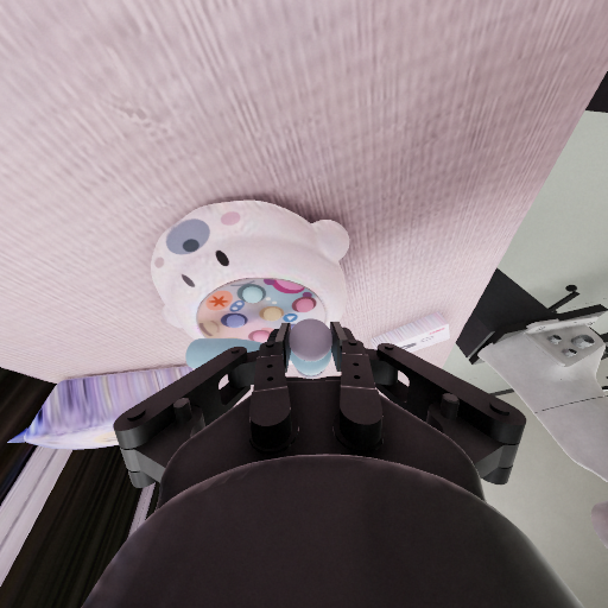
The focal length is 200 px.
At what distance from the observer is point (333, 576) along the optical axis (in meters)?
0.017

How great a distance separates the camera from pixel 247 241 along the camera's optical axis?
161mm

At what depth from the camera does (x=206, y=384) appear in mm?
85

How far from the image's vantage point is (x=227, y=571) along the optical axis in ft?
0.058

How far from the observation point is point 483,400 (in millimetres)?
69

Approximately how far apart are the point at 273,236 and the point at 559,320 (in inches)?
24.31

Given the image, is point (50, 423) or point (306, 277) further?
point (50, 423)

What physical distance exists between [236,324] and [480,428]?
18.8cm

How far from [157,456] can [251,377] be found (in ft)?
0.169

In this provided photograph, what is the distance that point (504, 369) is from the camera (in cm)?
44.9

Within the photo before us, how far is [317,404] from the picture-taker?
0.233 feet

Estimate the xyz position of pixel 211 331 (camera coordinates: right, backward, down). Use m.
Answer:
(-0.100, -0.217, 0.030)

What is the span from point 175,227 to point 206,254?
0.100ft

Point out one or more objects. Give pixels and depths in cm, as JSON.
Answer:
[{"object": "white stapler box", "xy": [429, 331], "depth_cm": 33.6}, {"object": "teal toy hammer", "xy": [312, 349], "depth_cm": 13.7}]

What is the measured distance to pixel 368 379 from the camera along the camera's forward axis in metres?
0.074

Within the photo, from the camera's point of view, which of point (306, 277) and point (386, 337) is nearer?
point (306, 277)

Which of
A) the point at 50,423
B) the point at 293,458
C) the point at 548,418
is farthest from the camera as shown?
the point at 548,418

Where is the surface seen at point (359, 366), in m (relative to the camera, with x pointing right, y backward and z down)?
(0.023, -0.083, 0.026)
